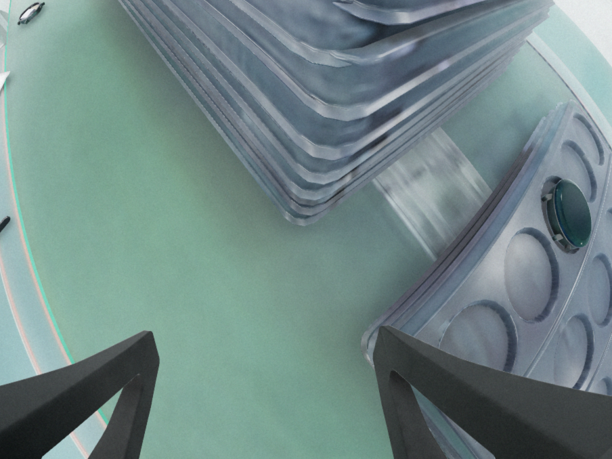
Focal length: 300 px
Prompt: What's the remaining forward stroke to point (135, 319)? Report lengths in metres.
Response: 0.07 metres

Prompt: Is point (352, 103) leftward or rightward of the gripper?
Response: right

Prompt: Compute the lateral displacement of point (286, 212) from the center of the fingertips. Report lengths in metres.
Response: right 0.01 metres

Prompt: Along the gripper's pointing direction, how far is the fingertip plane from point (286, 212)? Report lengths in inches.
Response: 3 inches

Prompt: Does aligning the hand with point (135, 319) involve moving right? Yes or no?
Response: no

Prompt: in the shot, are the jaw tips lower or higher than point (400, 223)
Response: lower

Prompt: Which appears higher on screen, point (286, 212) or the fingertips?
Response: point (286, 212)

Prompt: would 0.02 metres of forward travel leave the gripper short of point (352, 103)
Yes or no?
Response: no

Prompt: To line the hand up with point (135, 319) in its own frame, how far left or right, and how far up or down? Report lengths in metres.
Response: left 0.08 metres; down 0.05 metres

